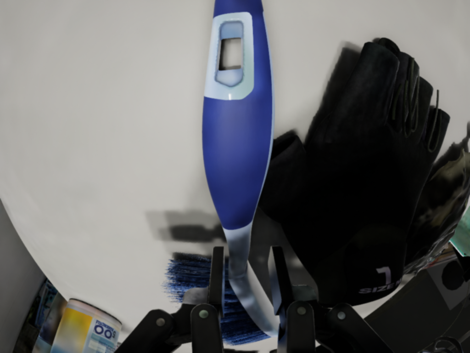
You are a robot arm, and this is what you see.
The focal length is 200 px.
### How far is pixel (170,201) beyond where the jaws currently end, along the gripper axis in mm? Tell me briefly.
18 mm.

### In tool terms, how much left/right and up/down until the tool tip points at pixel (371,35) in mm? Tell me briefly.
Approximately 63 mm right and 128 mm up.

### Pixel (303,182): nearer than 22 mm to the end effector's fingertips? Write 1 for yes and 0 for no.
0

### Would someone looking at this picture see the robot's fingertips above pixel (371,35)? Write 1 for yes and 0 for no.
0.

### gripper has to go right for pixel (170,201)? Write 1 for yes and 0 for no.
0

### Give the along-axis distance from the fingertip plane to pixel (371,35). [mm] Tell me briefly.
About 21 mm.

